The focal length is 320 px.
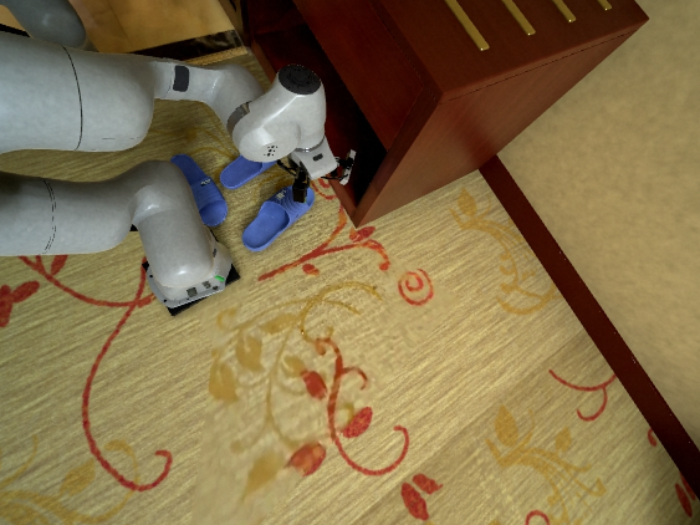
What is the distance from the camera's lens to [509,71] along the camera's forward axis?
0.530 m

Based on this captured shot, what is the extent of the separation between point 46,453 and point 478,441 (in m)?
1.132

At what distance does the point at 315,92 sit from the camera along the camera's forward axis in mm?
502

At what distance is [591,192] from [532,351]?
550 mm

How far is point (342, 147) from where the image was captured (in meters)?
1.040

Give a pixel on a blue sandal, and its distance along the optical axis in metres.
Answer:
(253, 239), 0.969 metres

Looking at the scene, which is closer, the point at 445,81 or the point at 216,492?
the point at 445,81

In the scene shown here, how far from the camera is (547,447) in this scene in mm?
1037

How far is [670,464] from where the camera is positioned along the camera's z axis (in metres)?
1.113

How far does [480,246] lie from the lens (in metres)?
1.164

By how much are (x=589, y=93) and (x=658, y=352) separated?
815 millimetres

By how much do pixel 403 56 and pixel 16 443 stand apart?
1.187 m

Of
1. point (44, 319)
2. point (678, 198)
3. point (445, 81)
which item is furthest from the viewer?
point (44, 319)

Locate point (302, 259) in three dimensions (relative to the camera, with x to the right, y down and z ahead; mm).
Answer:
(-149, -14, 1014)

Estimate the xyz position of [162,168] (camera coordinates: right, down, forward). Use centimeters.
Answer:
(-35.1, -17.8, 59.0)

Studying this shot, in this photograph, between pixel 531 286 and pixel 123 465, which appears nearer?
pixel 123 465

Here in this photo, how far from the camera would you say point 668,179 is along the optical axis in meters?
0.768

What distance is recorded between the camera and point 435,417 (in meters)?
0.985
